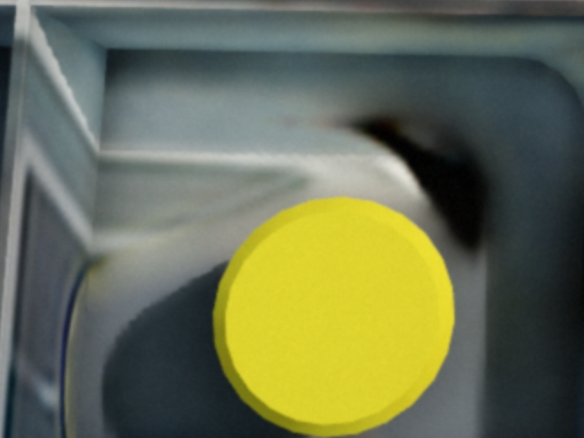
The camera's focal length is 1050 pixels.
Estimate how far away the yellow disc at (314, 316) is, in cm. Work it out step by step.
Physical size ≈ 3.2 cm
Edge pixels: (213, 316), (454, 316)
Size in the image = 454 - 213 = 241 px
Depth = focal length × physical size / size in the image = 1050 × 3.2 / 241 = 13.9 cm
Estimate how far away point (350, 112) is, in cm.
16.9
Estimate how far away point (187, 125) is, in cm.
17.0
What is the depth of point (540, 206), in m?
0.17
